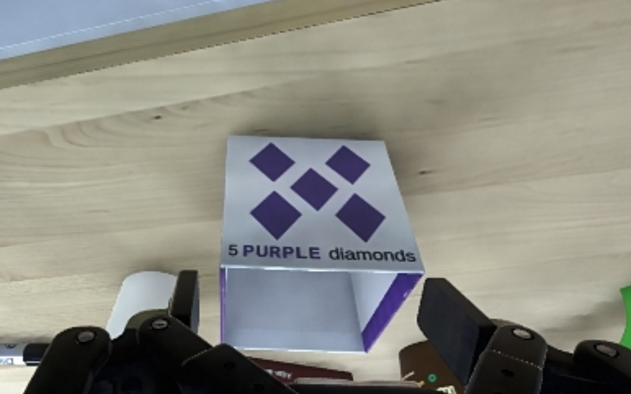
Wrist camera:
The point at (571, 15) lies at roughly 7.5 inches from the camera.
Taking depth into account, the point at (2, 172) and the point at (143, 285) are 4.6 inches apart.
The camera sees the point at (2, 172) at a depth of 8.1 inches.
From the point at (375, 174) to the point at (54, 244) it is 8.5 inches.
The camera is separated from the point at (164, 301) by 10.7 inches.
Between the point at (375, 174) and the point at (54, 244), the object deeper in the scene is the point at (54, 244).
